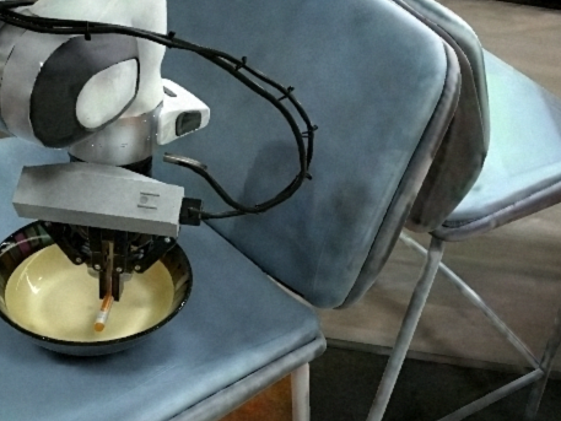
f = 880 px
Which object lies further away from the lens, point column 489, row 416 or point column 140, row 90?
Point column 489, row 416
What's the camera depth reading for the pale blue chair at column 505, row 158?
Around 1.23 metres
Compare the depth of point column 411, row 388 and point column 10, row 140; which is closer to the camera?
Point column 10, row 140
For point column 464, row 313 and point column 303, row 413, whose distance to the camera is larger?
Point column 464, row 313
Point column 435, row 292 — depth?
Around 1.91 metres
